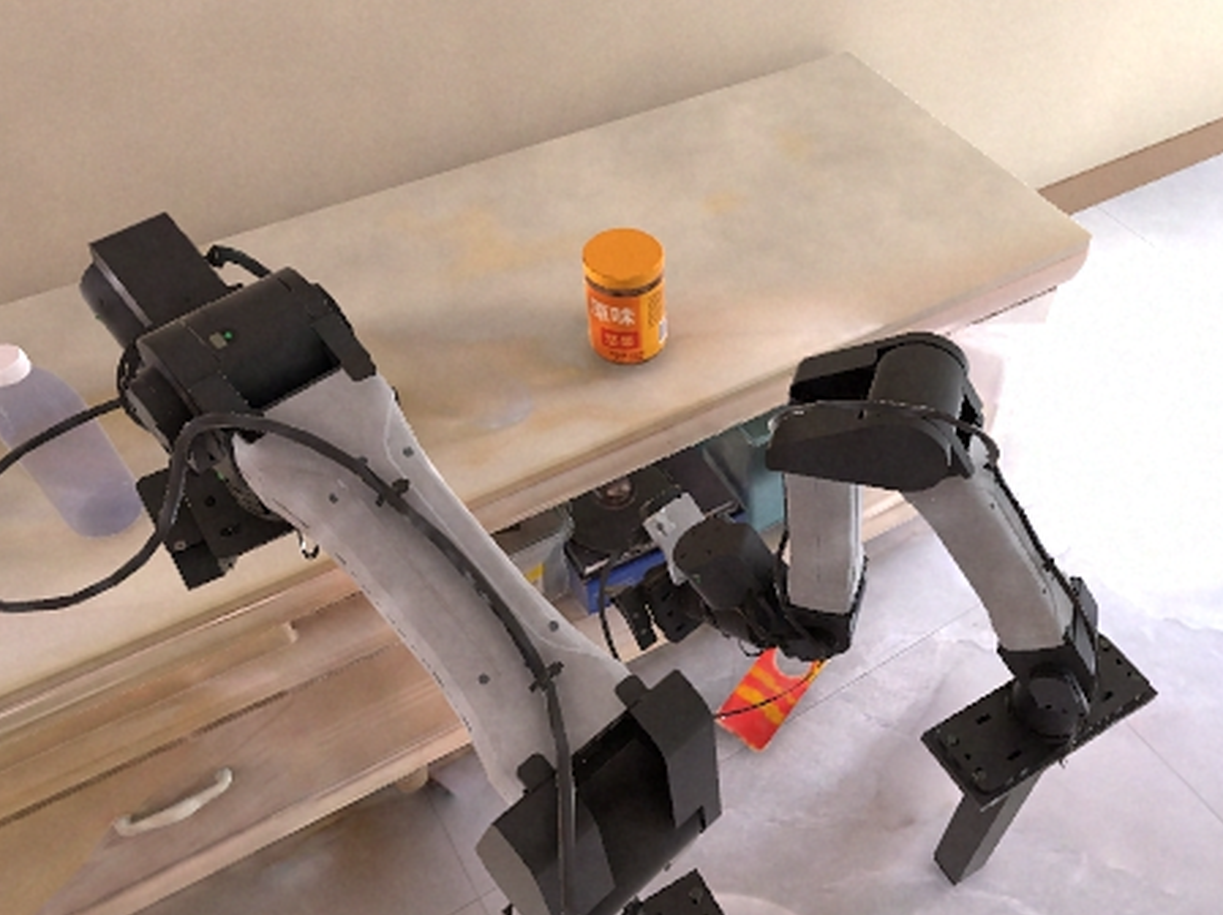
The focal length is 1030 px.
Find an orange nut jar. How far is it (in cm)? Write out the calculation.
Position in the image: (616, 339)
Edges: (588, 318), (664, 315)
Span in pixels = sqrt((664 - 588)^2 + (318 - 315)^2) = 76 px
Real span ≈ 7.2 cm
Depth = focal length * real span / span in pixels = 1030 * 7.2 / 76 = 97.6 cm
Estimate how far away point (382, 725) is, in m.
1.100
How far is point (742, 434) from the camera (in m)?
1.223
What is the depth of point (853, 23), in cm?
142.2
